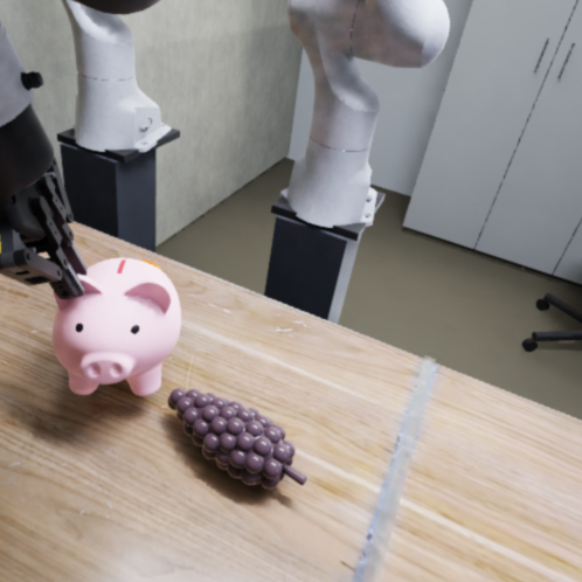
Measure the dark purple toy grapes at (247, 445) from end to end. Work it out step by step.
True span ~ 15.7 cm
Edge pixels: (170, 393), (304, 483)
Apparent span = sqrt((304 - 170)**2 + (483 - 393)**2) = 161 px
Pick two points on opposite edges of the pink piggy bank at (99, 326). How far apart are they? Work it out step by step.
True span ~ 11.7 cm
Edge pixels: (52, 325), (181, 328)
Apparent span = sqrt((181 - 52)**2 + (328 - 325)**2) = 129 px
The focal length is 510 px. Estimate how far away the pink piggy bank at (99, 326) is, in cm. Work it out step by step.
Depth = focal length * true span / apparent span = 510 * 11.7 / 129 = 46.3 cm
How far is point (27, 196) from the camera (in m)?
0.373
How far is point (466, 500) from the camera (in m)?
0.504
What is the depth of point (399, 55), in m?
0.748
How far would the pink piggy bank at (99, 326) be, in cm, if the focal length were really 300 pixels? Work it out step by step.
Depth = focal length * true span / apparent span = 300 * 11.7 / 129 = 27.2 cm
